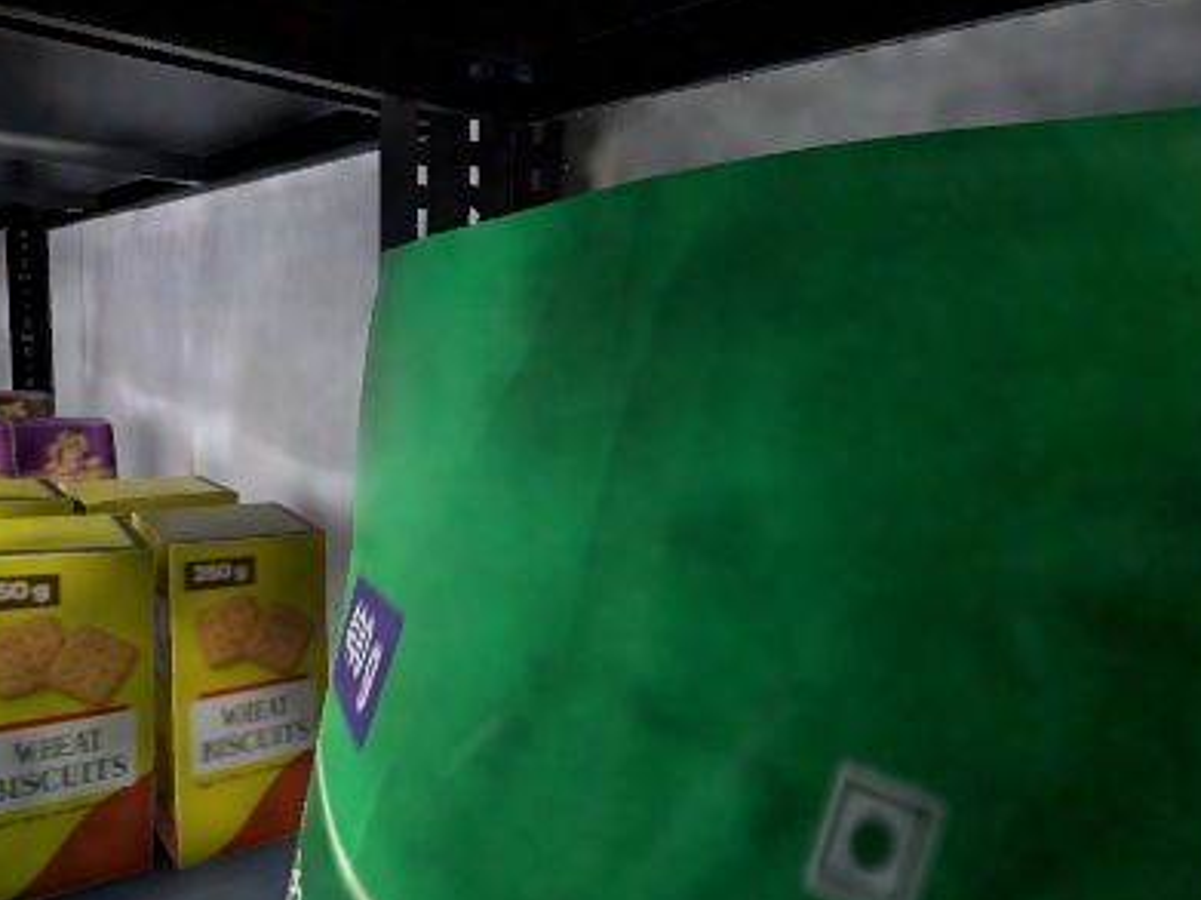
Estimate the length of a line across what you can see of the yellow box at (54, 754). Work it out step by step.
Actual span ≈ 18.1 cm
Edges: (44, 516), (61, 893)
Span in the image = √((61 - 44)² + (893 - 516)²) = 377 px
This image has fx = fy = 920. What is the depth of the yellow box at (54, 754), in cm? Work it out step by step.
Depth = focal length · actual span / span in the image = 920 · 18.1 / 377 = 44.2 cm
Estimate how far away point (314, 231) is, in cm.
61.7
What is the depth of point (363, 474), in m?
0.192
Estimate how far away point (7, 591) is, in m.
0.406
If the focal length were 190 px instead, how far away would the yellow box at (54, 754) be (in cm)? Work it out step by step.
Depth = focal length · actual span / span in the image = 190 · 18.1 / 377 = 9.1 cm
